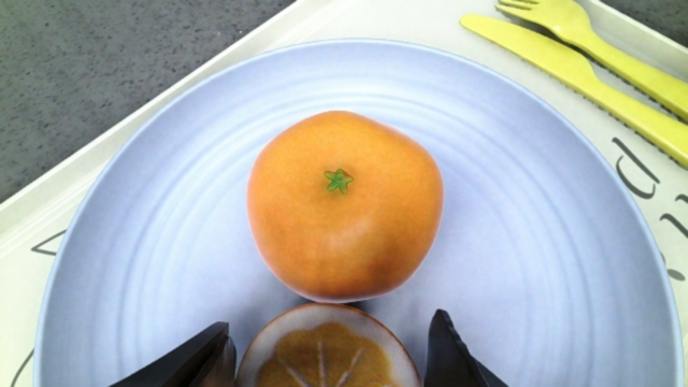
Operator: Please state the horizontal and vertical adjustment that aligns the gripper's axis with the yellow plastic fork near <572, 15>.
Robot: 12.7 cm to the right; 13.2 cm up
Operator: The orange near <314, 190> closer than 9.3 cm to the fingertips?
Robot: Yes
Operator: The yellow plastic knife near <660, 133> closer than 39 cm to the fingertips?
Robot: Yes
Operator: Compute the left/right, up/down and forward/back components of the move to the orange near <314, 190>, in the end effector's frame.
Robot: 0.5 cm to the left; 5.0 cm up; 0.7 cm forward
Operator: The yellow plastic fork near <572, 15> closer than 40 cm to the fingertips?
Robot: Yes
